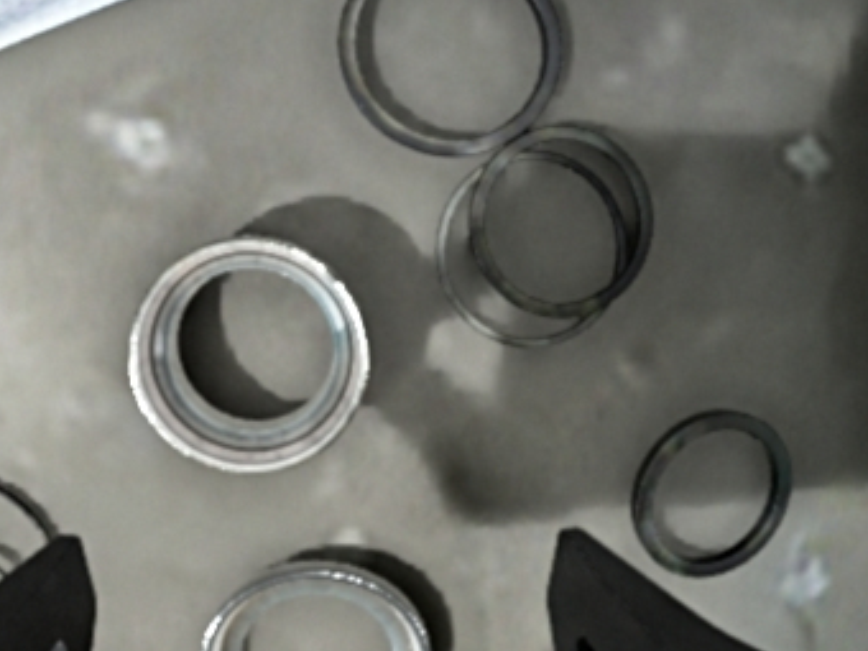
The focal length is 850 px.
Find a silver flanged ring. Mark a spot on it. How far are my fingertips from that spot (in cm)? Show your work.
Where the fingertips would meet: at (320, 573), depth ≈ 10.5 cm
Silver flanged ring: at (169, 419), depth ≈ 14.5 cm
Forward = object depth - fingertip depth = 14.5 - 10.5 = 4.0 cm
Right of the fingertips ≈ -2.8 cm
Down from the fingertips ≈ -1.1 cm
Total distance = sqrt(forward^2 + right^2 + down^2) = sqrt(4.0^2 + (-2.8)^2 + (-1.1)^2) = 5.0 cm
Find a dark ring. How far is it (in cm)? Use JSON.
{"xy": [659, 450], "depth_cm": 15.7}
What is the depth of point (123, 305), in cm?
15.8
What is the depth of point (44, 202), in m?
0.158
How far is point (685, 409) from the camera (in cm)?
16.2
